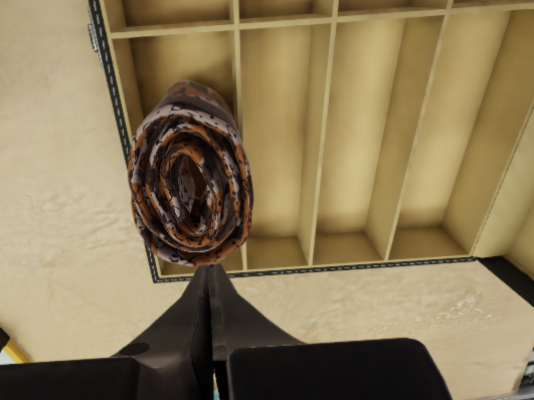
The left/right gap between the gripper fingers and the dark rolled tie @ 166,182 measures 2.3 cm left.
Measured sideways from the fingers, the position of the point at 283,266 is 5.5 cm right.
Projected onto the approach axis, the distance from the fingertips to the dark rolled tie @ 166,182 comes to 6.3 cm.
